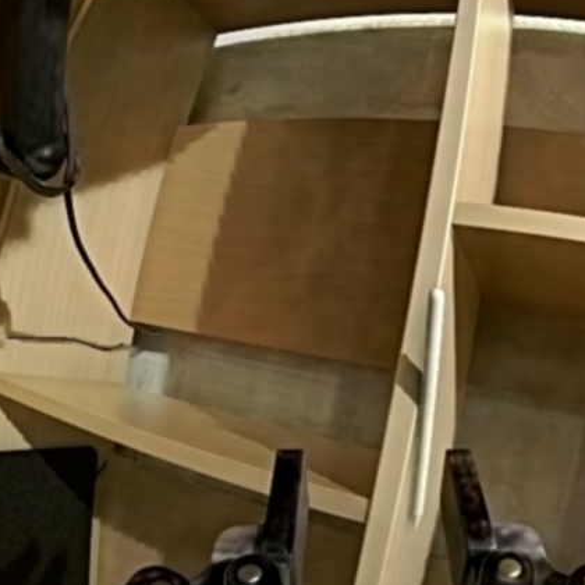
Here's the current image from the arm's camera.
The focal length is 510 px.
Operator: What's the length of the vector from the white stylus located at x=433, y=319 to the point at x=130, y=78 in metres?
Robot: 0.577
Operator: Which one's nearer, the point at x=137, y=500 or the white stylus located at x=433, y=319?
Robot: white stylus located at x=433, y=319
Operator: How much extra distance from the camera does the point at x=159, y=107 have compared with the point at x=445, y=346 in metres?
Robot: 0.360
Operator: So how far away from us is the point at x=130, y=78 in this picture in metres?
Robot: 0.647
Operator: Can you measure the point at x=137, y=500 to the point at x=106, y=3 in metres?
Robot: 0.673
